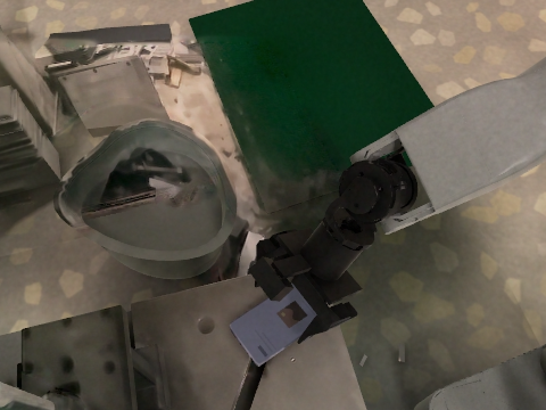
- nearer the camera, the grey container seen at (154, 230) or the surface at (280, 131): The grey container seen at (154, 230).
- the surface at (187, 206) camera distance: 1.42 m.
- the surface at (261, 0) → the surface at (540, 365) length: 1.69 m.
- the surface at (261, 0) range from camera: 2.14 m.
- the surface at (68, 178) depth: 1.32 m.
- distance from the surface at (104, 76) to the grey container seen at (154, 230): 0.81 m.
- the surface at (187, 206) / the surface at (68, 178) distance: 0.32 m.
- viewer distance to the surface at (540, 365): 1.15 m.
